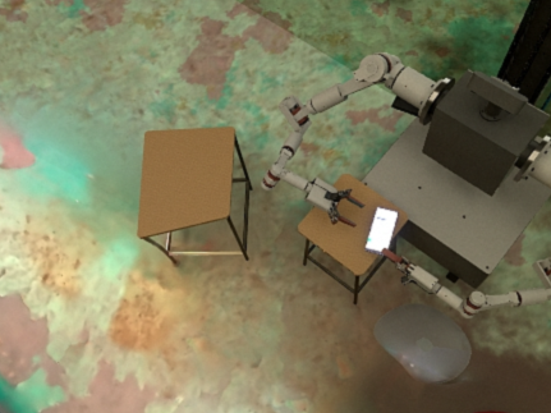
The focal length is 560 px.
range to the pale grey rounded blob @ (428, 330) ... 2.12 meters
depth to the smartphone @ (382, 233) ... 1.92 meters
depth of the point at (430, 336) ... 2.11 meters
